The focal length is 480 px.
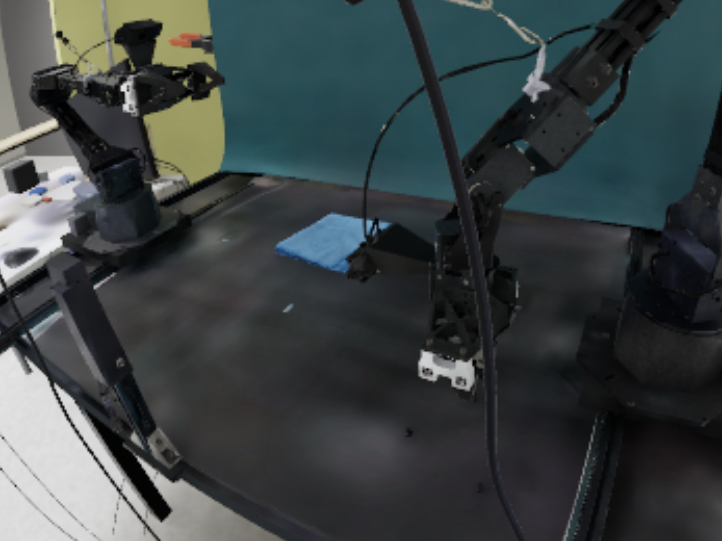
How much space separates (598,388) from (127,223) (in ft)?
2.693

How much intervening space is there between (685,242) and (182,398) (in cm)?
58.1

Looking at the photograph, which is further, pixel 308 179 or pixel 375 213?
pixel 308 179

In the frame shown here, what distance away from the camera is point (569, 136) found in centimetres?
29.9

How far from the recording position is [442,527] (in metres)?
0.360

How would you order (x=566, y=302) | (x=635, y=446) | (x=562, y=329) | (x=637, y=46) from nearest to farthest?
(x=637, y=46), (x=635, y=446), (x=562, y=329), (x=566, y=302)

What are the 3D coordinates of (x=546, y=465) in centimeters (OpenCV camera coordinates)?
(17.0, 18.3, 39.9)

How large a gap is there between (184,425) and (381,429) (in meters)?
0.222

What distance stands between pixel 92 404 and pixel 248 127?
2.742 feet

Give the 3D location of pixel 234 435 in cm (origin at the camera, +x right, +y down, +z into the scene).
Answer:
(-13.7, 17.2, 47.6)

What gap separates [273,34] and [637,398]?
1.018 meters

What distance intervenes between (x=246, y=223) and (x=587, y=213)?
2.172ft

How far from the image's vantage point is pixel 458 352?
1.205 ft

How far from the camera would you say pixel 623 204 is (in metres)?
0.759

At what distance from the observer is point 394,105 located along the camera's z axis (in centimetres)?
94.3

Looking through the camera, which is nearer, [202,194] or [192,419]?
[192,419]

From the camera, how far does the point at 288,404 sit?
0.511 m

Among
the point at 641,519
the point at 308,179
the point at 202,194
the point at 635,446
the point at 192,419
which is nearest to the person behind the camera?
the point at 641,519

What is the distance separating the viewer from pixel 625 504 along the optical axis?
344 millimetres

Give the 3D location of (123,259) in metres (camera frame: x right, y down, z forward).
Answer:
(-0.437, -0.023, 0.809)

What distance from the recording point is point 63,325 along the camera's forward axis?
2.277 feet

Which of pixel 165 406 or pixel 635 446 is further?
pixel 165 406

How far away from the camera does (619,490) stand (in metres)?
0.359
